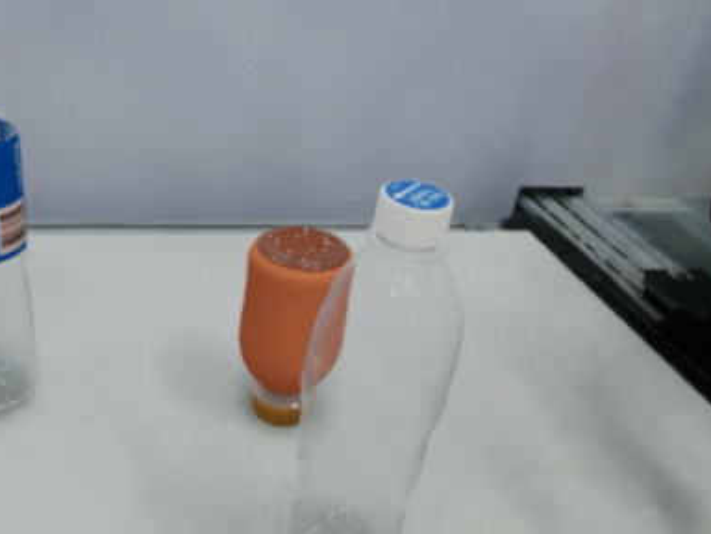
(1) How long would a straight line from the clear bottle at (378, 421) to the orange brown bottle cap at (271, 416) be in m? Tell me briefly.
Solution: Around 0.182 meters, point to point.
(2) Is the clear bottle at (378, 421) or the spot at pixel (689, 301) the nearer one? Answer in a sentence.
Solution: The nearer one is the clear bottle at (378, 421).
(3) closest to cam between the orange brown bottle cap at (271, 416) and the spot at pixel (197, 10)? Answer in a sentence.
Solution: The nearer one is the orange brown bottle cap at (271, 416).
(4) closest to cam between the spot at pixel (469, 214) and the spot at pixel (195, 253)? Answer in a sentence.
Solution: The spot at pixel (195, 253) is closer to the camera.
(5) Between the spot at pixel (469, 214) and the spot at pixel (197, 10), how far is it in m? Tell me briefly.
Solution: Around 0.379 meters, point to point.
